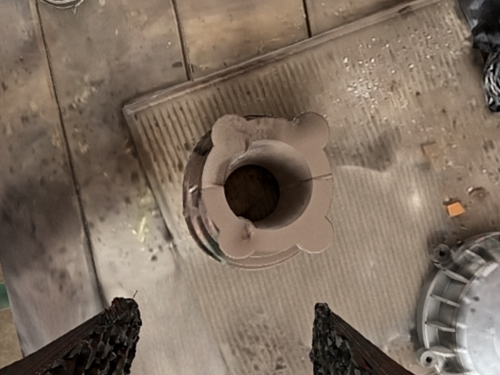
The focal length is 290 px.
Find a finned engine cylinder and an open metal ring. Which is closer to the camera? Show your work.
Finned engine cylinder: at (279, 243), depth ≈ 19.4 cm
Open metal ring: at (63, 8), depth ≈ 27.6 cm
Compare the depths: 19.4 < 27.6
Answer: finned engine cylinder
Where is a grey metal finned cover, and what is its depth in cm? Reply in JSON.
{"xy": [498, 330], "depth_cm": 28.3}
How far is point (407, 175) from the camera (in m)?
0.317
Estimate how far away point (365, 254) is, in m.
0.316
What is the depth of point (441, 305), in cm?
30.6
